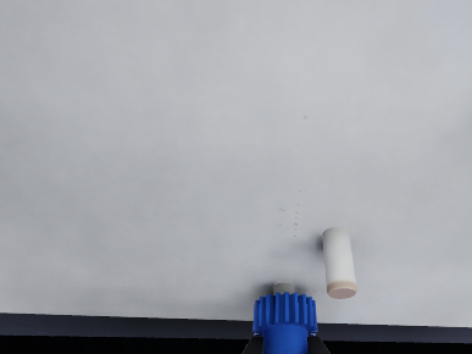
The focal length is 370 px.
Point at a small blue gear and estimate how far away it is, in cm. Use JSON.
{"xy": [276, 315], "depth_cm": 11.7}
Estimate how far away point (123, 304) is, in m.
0.148
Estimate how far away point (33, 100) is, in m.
0.067
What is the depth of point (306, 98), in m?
0.066
